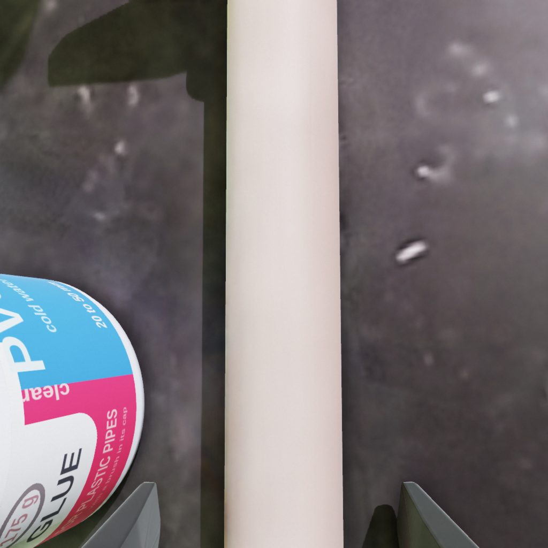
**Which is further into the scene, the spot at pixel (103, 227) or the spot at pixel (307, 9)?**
The spot at pixel (103, 227) is the farther one.

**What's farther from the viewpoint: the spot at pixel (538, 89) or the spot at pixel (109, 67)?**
I think the spot at pixel (109, 67).

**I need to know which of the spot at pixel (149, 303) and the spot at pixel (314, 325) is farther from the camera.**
The spot at pixel (149, 303), by depth.

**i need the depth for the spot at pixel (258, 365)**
Estimated at 115mm.

